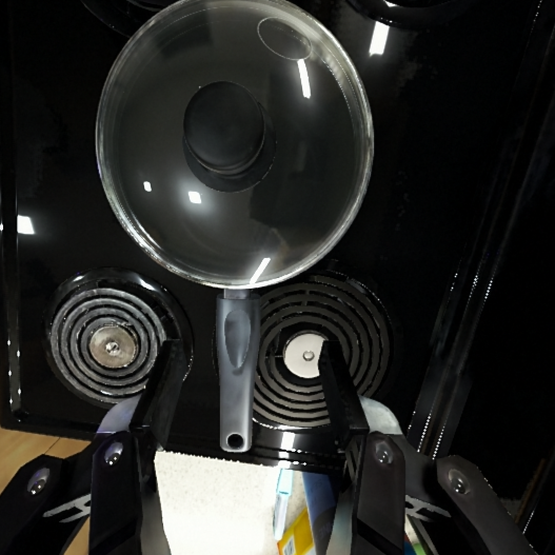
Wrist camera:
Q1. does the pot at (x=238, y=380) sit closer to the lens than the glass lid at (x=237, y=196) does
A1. No.

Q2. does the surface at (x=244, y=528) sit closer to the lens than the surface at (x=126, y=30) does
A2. No.

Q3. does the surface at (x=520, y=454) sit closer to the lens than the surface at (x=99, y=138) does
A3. No.

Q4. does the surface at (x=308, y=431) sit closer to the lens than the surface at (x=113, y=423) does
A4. No.

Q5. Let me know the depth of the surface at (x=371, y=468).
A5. Seen from the camera, the surface at (x=371, y=468) lies at a depth of 7.0 centimetres.

